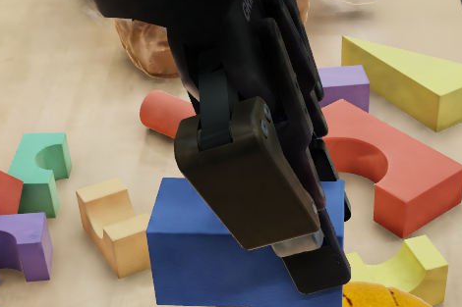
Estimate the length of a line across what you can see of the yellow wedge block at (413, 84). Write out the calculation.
Real span ≈ 6.2 cm
Endpoints: (407, 113), (421, 54)
Span in the image = √((421 - 407)² + (113 - 54)²) = 61 px
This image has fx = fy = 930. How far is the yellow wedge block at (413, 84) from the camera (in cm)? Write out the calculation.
Distance = focal length × real span / span in the image = 930 × 6.2 / 61 = 94.5 cm
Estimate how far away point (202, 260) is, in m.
0.355
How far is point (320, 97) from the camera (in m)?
0.373
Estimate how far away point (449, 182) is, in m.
0.762
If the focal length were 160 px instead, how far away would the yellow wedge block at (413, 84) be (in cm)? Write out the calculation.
Distance = focal length × real span / span in the image = 160 × 6.2 / 61 = 16.3 cm
